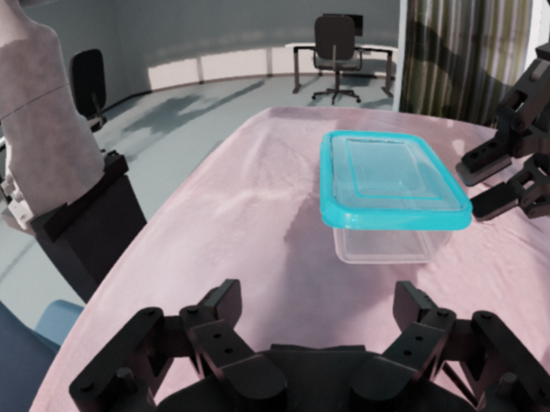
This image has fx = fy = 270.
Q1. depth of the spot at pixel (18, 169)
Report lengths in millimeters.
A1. The depth is 189 mm.

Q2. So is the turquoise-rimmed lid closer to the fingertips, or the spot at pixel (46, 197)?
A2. Should be the turquoise-rimmed lid.

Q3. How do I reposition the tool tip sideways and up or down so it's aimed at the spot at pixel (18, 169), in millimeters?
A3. You'd go 354 mm left and 97 mm up.

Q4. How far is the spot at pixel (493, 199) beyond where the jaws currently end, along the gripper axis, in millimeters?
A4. It's 37 mm.

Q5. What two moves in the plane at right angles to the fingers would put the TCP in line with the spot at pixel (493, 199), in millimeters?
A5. Go 134 mm right and 53 mm up.

